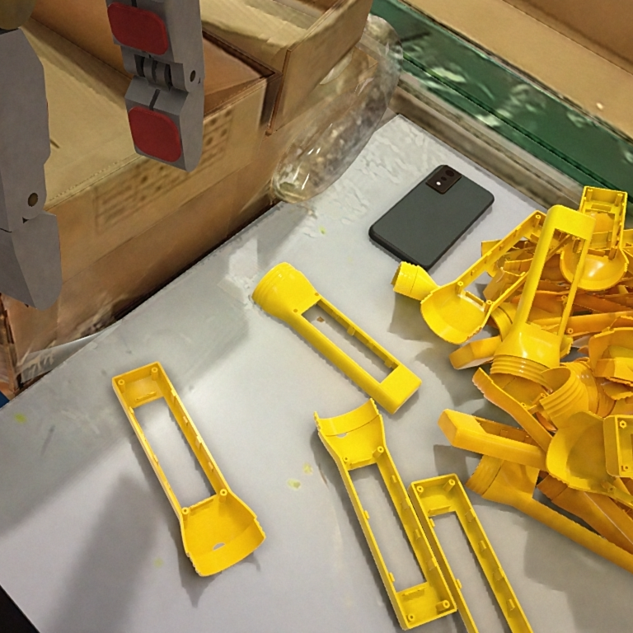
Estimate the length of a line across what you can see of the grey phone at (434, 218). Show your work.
True size ≈ 7.7 cm
Endpoints: (407, 192), (458, 241)
Size in the image = √((458 - 407)² + (241 - 192)²) = 71 px
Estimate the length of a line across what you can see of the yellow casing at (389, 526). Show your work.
True size ≈ 16.1 cm
Endpoints: (345, 413), (427, 622)
Size in the image = √((427 - 345)² + (622 - 413)²) = 225 px
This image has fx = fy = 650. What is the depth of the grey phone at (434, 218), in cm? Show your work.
Depth = focal length × true size / size in the image = 650 × 7.7 / 71 = 70.5 cm
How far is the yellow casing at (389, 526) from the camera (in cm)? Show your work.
Depth = focal length × true size / size in the image = 650 × 16.1 / 225 = 46.5 cm
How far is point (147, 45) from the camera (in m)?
0.310
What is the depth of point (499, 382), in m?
0.546
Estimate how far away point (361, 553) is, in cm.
47.1
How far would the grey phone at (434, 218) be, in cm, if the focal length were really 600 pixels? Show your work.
Depth = focal length × true size / size in the image = 600 × 7.7 / 71 = 65.1 cm
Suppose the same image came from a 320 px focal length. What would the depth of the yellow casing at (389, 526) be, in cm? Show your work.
Depth = focal length × true size / size in the image = 320 × 16.1 / 225 = 22.9 cm
